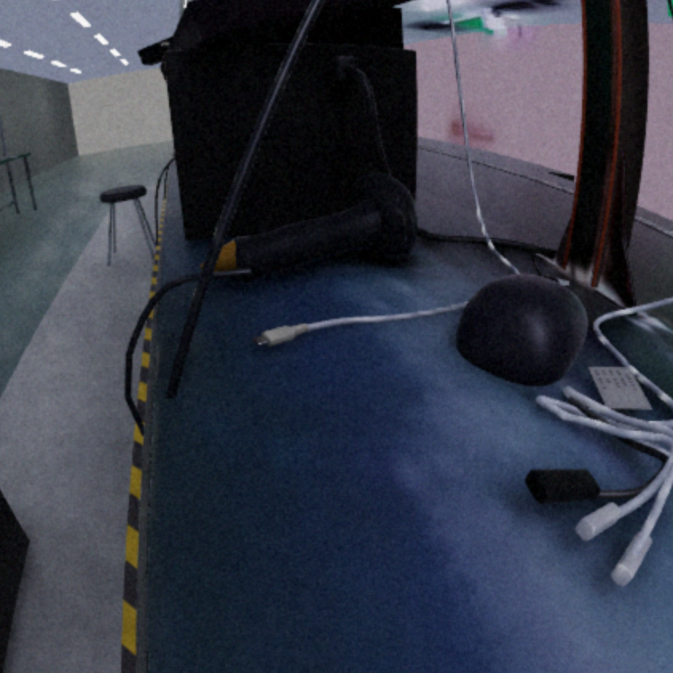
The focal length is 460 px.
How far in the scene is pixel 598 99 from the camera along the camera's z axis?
311 millimetres

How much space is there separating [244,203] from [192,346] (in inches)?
8.64

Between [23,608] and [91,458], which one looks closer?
[23,608]

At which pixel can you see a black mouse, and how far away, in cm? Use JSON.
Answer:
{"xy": [538, 348], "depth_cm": 22.5}

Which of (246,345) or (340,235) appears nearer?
(246,345)

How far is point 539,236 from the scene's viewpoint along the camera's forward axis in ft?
1.706

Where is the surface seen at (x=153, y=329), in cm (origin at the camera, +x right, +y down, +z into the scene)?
(-11.3, -0.6, 27.2)

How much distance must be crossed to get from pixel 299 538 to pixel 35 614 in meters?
1.077

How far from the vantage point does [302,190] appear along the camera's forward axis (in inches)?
17.21

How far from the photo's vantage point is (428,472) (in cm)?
17.3

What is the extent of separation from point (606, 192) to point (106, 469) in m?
1.382

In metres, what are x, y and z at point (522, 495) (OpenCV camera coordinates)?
(0.075, 0.058, 0.164)

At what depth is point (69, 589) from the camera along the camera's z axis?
84.6 cm

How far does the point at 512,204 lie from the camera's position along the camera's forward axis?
68.4 cm

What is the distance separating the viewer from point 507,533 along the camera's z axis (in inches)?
5.81

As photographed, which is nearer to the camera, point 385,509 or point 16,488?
point 385,509

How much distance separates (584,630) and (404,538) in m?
0.071

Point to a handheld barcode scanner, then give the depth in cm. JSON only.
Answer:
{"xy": [378, 201], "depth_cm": 35.7}

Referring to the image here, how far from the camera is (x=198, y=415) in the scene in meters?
0.196
